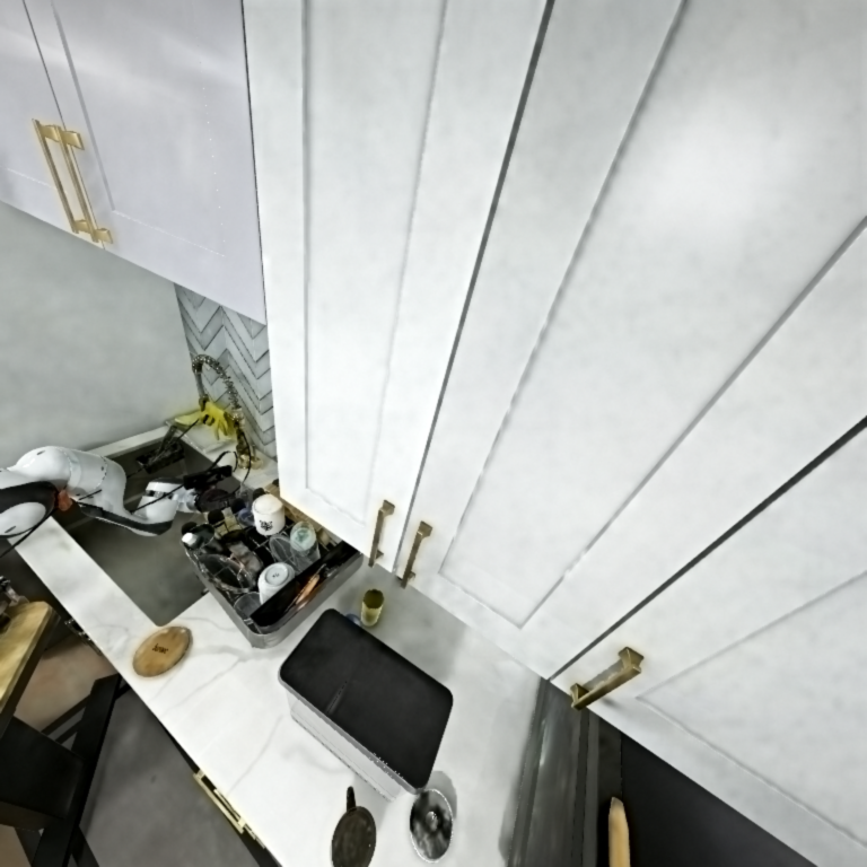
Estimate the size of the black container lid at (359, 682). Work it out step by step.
Physical span ≈ 28.4 cm
Edge pixels: (302, 638), (440, 745)
Apparent span = √((440 - 302)² + (745 - 638)²) = 175 px
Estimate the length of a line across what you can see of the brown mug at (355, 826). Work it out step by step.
Physical span ≈ 6.4 cm
Edge pixels: (336, 826), (375, 826)
Apparent span = 375 - 336 = 39 px
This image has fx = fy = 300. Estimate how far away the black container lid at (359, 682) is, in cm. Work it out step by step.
Depth = focal length · physical span / apparent span = 300 · 28.4 / 175 = 48.7 cm
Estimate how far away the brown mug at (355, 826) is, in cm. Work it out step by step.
Depth = focal length · physical span / apparent span = 300 · 6.4 / 39 = 49.2 cm
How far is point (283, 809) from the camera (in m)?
0.537
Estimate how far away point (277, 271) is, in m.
0.390
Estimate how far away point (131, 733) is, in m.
1.154
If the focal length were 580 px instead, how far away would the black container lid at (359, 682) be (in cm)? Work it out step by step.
Depth = focal length · physical span / apparent span = 580 · 28.4 / 175 = 94.1 cm
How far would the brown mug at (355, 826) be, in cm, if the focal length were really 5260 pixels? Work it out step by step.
Depth = focal length · physical span / apparent span = 5260 · 6.4 / 39 = 863.2 cm
